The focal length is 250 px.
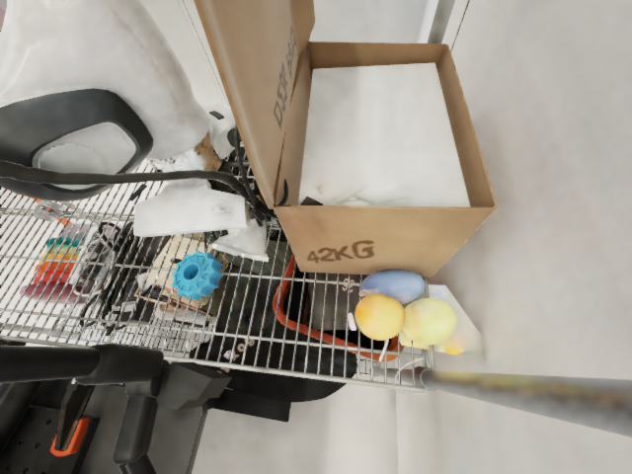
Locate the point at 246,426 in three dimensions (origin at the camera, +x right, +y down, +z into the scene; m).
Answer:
(-0.258, 0.702, 0.944)

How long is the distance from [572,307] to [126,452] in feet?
1.290

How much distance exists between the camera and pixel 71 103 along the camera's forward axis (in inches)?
7.23

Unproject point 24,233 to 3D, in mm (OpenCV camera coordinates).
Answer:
(-1650, -20, 1438)

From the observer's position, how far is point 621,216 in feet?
0.655

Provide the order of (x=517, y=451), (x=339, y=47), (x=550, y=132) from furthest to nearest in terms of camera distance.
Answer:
(x=339, y=47), (x=517, y=451), (x=550, y=132)

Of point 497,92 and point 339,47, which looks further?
point 339,47

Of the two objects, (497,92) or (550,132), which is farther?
(497,92)

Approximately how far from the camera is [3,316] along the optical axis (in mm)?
1222

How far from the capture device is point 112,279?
0.980 meters

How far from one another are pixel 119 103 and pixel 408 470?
1.038 m

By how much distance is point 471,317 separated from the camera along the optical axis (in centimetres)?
42.3

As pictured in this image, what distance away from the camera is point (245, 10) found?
0.613 feet

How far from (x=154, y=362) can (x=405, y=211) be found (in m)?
0.266

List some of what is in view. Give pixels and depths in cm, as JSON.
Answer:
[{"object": "blue scalloped ring", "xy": [205, 270], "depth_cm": 43.8}]

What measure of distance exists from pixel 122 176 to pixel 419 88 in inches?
15.37

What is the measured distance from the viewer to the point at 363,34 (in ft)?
3.074

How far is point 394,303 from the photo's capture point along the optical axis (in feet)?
1.205
